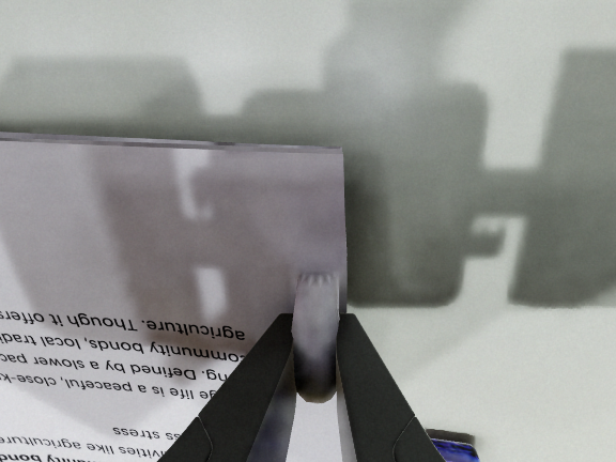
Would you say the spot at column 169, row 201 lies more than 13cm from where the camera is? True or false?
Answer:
False.
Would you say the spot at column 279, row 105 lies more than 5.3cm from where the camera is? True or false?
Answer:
True.
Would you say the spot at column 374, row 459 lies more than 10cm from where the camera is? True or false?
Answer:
False.
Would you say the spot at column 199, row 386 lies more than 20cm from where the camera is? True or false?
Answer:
False.
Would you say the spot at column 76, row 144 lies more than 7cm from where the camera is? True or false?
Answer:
True.
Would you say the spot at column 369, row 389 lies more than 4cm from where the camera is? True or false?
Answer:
True.
